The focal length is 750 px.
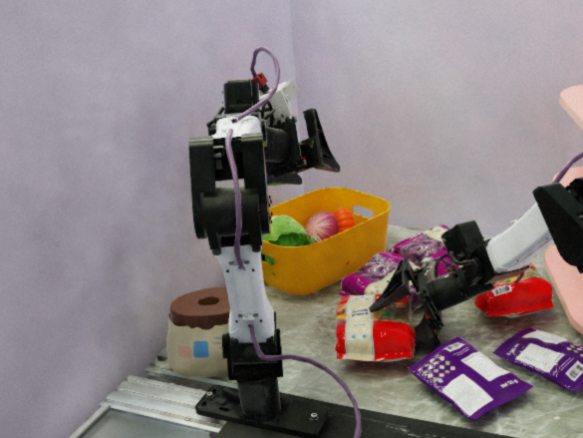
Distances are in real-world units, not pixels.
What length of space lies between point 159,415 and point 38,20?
0.611 m

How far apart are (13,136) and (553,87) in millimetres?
1075

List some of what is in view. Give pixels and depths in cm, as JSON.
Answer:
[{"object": "flat purple candy bag", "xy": [467, 378], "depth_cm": 116.6}]

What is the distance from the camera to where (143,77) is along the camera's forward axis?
1.275m

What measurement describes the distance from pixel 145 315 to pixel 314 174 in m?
0.713

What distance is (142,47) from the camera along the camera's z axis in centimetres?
126.7

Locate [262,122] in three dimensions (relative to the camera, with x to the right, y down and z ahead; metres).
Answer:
(-0.043, -0.145, 1.152)

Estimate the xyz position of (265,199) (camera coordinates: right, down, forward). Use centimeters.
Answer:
(-3.1, -2.3, 91.5)

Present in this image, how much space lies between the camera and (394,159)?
70.57 inches

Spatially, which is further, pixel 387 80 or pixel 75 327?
pixel 387 80

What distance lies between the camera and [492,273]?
1.181 m

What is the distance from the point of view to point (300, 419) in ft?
3.648

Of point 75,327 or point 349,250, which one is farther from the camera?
point 349,250

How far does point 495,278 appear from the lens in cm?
119.7

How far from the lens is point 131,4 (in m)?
1.232

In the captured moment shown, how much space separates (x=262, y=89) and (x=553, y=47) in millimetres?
632

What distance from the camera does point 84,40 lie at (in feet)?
3.728

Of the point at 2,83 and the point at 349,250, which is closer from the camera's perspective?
the point at 2,83
